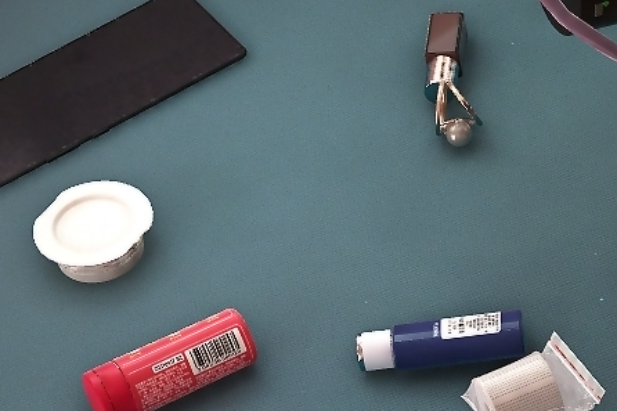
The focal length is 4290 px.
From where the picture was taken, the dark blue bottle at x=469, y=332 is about 7ft away.
